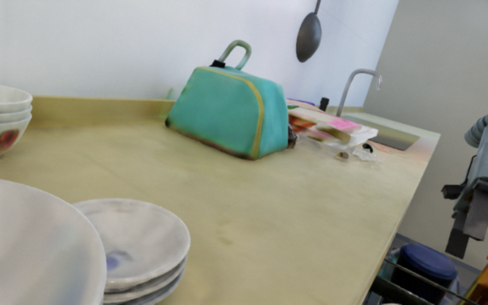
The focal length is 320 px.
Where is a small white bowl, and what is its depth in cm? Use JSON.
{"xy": [13, 117], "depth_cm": 38.4}
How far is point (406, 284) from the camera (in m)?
1.56
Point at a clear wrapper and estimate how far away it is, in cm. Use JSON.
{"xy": [358, 152], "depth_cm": 99.6}
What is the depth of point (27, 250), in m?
0.14
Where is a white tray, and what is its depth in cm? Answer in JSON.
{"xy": [323, 122], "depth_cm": 84.6}
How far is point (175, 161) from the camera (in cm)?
55.8
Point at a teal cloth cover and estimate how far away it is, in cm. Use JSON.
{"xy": [239, 102], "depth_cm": 66.1}
